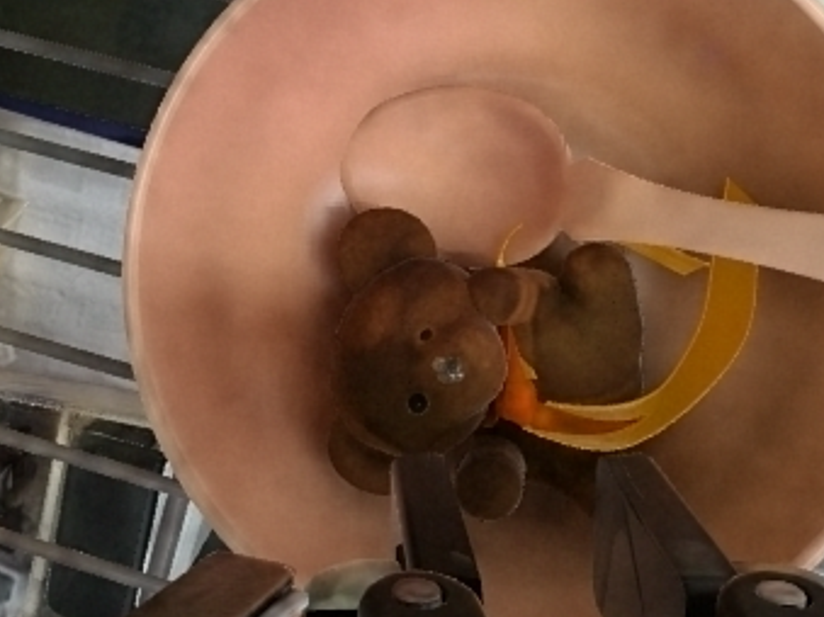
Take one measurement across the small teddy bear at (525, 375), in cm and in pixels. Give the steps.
Real size ≈ 6.1 cm
Edges: (333, 351), (699, 398)
Apparent size = √((699 - 333)² + (398 - 351)²) = 369 px
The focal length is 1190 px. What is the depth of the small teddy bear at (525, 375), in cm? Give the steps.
Depth = focal length × real size / apparent size = 1190 × 6.1 / 369 = 19.7 cm
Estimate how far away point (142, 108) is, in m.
0.611
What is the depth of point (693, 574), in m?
0.127
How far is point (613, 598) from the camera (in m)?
0.154
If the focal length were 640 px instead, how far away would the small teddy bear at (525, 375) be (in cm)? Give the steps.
Depth = focal length × real size / apparent size = 640 × 6.1 / 369 = 10.6 cm
